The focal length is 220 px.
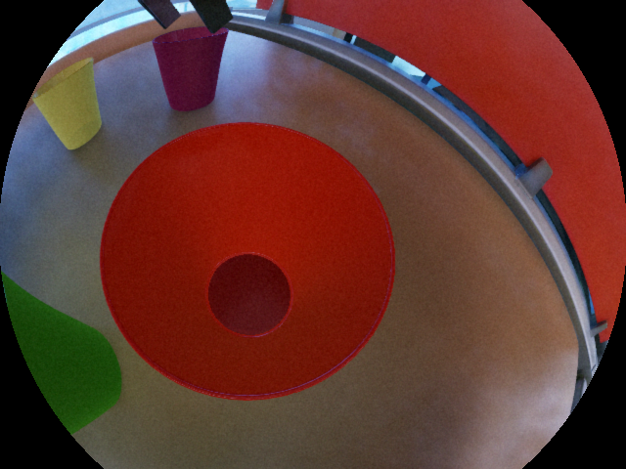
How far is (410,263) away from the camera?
161mm

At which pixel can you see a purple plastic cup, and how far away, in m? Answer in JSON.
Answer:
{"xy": [195, 71], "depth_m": 0.138}

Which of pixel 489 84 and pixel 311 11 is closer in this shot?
pixel 489 84

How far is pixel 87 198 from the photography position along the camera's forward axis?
0.107 meters

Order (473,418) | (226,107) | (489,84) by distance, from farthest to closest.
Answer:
(489,84)
(226,107)
(473,418)

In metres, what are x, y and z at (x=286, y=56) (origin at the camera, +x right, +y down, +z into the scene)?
(-0.052, -0.348, 0.319)

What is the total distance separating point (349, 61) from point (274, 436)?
1.725ft

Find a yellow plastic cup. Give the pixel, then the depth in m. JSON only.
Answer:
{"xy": [88, 135], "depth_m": 0.123}

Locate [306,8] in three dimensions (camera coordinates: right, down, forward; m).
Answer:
(-0.015, -0.517, 0.300)

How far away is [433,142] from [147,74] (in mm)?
478

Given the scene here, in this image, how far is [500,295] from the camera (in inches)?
7.01

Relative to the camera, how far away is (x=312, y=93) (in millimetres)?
252

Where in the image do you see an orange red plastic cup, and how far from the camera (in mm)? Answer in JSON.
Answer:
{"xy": [281, 225], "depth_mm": 104}

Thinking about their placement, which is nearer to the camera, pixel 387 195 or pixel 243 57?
pixel 387 195

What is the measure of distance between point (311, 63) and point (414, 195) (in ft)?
1.069

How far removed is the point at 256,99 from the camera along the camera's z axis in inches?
8.42

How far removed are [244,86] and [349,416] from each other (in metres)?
0.345

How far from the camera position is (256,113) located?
19.9 cm

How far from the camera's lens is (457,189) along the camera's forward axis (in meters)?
0.241

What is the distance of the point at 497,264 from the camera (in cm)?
20.0
